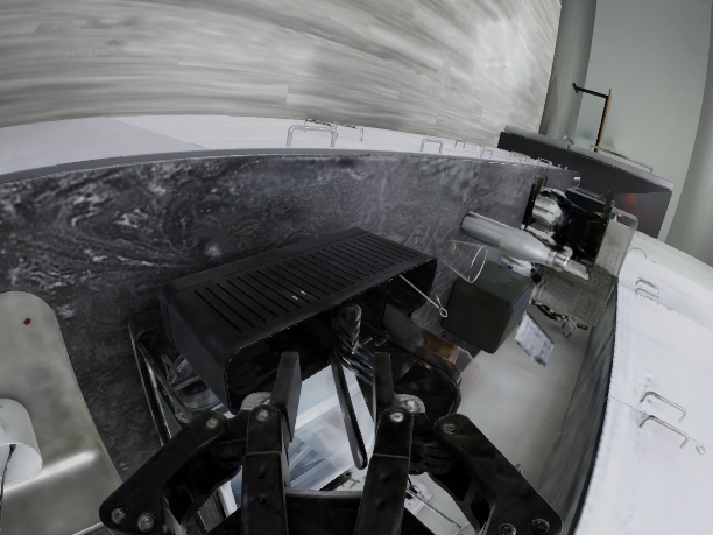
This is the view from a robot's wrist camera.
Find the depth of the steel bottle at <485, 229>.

Roughly 788 millimeters.

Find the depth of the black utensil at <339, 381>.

Roughly 267 millimeters.

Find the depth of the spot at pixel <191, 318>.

Roughly 233 millimeters.

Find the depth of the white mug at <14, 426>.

Roughly 277 millimeters.

